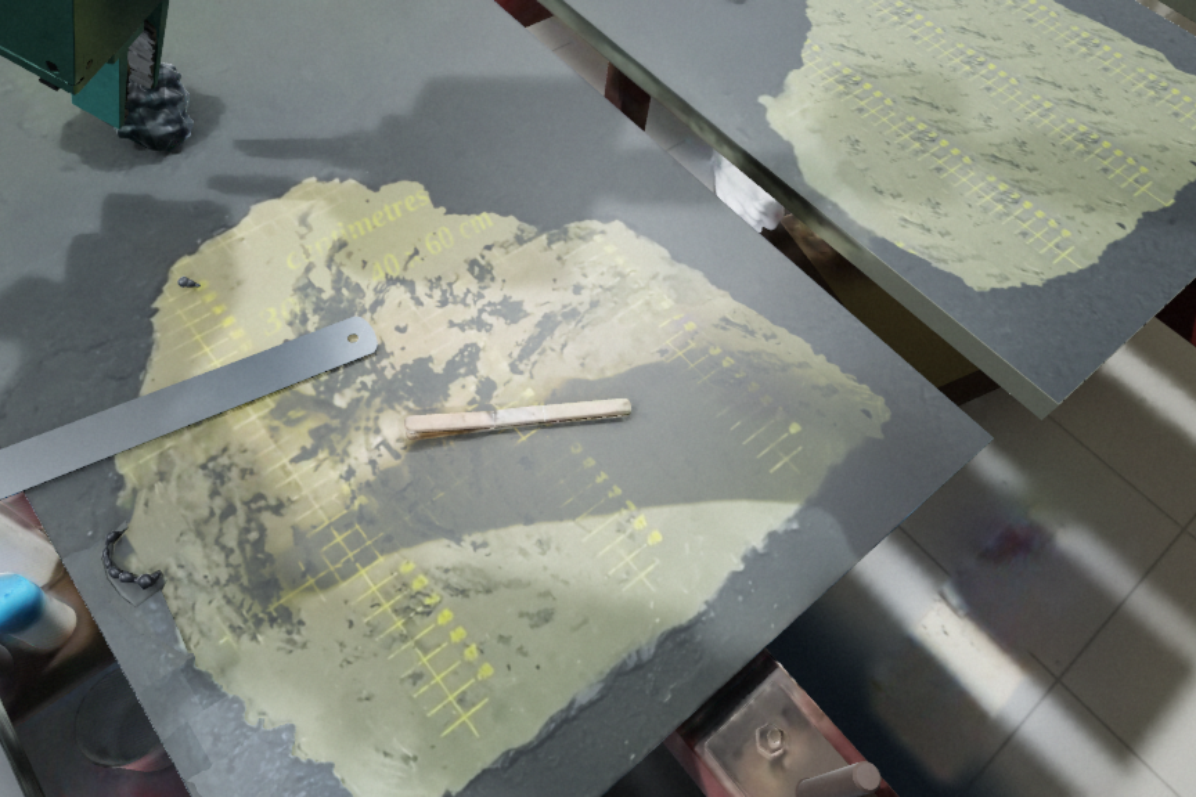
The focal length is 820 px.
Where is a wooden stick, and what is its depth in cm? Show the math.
Position in the image: (446, 428)
Edge pixels: (404, 428), (631, 409)
Span in the image = √((631 − 404)² + (428 − 409)²) = 228 px
Actual span ≈ 11.5 cm
Depth = focal length × actual span ÷ span in the image = 820 × 11.5 ÷ 228 = 41.4 cm
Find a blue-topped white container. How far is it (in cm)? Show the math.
Position in the image: (13, 603)
Edge pixels: (12, 636), (35, 584)
Span in the image = √((35 − 12)² + (636 − 584)²) = 57 px
Actual span ≈ 6.4 cm
Depth = focal length × actual span ÷ span in the image = 820 × 6.4 ÷ 57 = 92.1 cm
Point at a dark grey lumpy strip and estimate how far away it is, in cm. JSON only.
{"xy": [151, 583], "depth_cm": 35.6}
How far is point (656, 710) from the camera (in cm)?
35.1
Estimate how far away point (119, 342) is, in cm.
42.1
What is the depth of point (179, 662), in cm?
34.3
